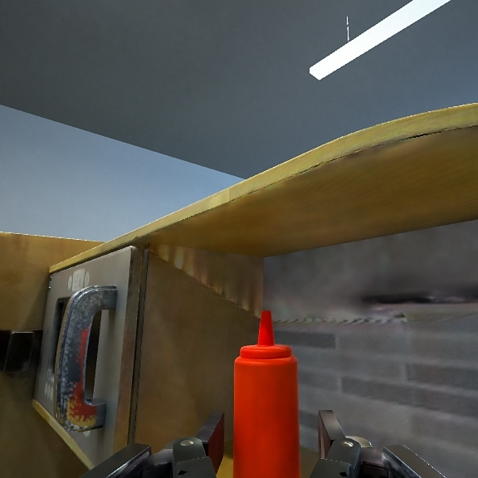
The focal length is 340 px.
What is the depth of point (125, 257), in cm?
27.1
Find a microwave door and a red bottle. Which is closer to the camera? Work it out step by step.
Microwave door: at (95, 320), depth ≈ 33.4 cm
Red bottle: at (267, 404), depth ≈ 16.3 cm
Depths: 16.3 < 33.4
Closer: red bottle
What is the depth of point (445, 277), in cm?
22.4
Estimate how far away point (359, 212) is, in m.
0.196
